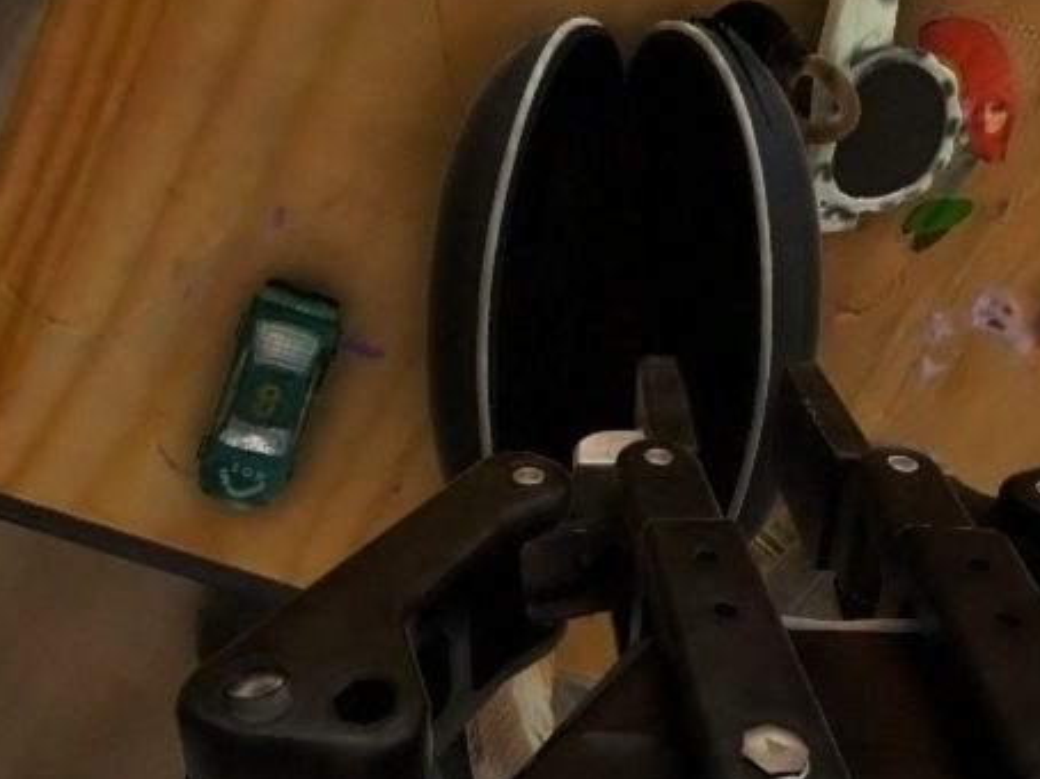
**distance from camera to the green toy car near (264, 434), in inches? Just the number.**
10

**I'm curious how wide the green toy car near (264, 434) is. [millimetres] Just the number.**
25

